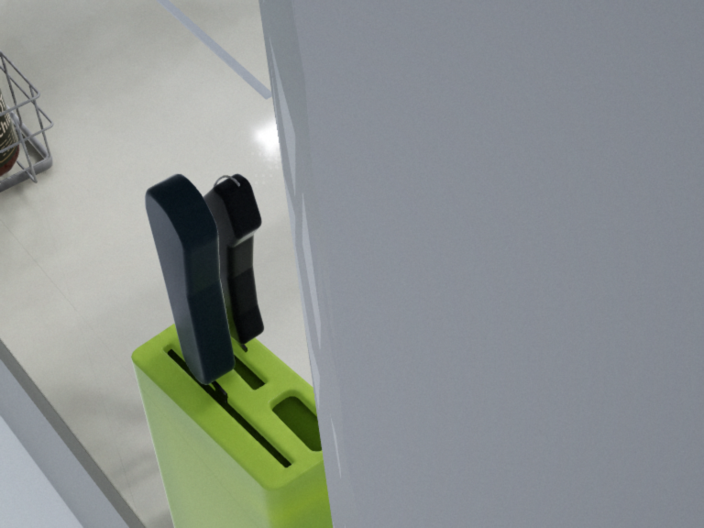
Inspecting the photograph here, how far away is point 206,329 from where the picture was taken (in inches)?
27.33

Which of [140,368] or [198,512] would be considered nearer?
[140,368]

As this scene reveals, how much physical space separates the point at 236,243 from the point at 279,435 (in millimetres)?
101

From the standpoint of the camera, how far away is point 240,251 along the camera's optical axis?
2.239 feet

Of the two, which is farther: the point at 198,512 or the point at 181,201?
the point at 198,512

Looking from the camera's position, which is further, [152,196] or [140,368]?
[140,368]

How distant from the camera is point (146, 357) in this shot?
29.76 inches

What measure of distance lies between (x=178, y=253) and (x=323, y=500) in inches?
5.89

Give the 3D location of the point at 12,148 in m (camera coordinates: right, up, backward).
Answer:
(-0.244, 0.083, -1.126)

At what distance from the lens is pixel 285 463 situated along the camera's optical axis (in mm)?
712

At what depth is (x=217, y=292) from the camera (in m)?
0.68

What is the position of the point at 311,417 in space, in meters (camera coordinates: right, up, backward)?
(-0.019, -0.071, -0.728)

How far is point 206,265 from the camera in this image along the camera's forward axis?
26.08 inches

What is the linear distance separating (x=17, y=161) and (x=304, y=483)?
524 millimetres

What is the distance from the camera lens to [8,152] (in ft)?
3.68

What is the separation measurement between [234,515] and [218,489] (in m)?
0.01

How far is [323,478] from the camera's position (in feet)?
2.35
